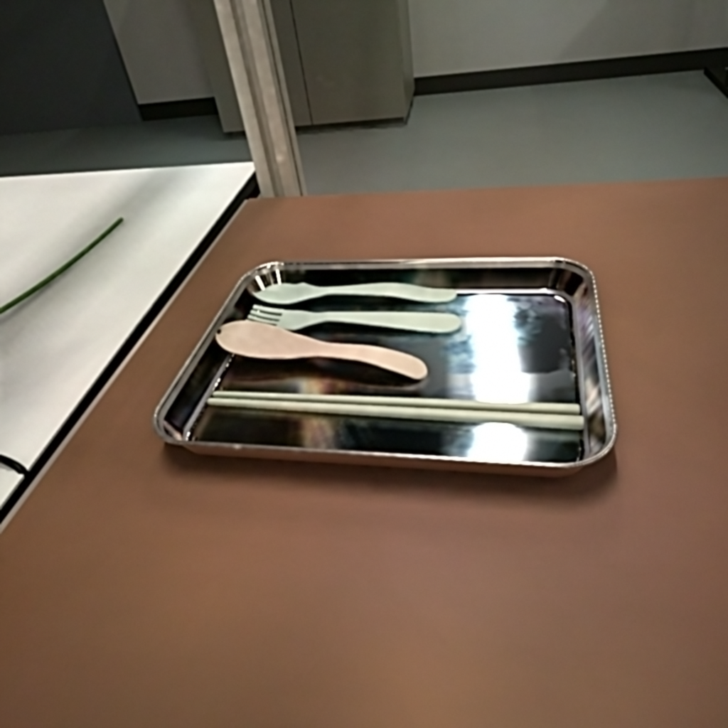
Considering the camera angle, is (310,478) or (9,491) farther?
(9,491)

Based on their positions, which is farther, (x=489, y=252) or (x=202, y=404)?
(x=489, y=252)

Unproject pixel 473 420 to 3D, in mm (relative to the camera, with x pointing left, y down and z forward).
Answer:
(-61, 32, 353)

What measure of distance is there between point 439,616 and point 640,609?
3.30 inches

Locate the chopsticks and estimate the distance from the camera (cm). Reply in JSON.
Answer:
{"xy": [565, 424], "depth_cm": 33.9}

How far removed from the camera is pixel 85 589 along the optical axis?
1.003 feet

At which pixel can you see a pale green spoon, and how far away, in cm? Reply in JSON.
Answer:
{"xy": [300, 294], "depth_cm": 48.2}

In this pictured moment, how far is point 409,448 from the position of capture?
13.68 inches

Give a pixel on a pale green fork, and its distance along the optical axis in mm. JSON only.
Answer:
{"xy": [288, 318], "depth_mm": 459}

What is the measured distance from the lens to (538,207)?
558 millimetres

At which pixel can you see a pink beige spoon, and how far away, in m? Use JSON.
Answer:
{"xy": [244, 344], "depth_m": 0.432}

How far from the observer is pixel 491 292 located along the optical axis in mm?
456

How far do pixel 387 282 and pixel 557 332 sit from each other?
0.132m

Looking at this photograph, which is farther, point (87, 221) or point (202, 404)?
point (87, 221)

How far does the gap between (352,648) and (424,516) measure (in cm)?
7.4

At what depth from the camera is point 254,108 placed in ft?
2.049

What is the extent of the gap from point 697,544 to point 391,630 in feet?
0.466

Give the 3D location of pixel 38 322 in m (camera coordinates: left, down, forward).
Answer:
(0.268, -0.034, 0.517)

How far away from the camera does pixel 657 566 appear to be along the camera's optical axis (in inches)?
10.89

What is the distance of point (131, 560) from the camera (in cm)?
31.6

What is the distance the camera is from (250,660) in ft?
0.877
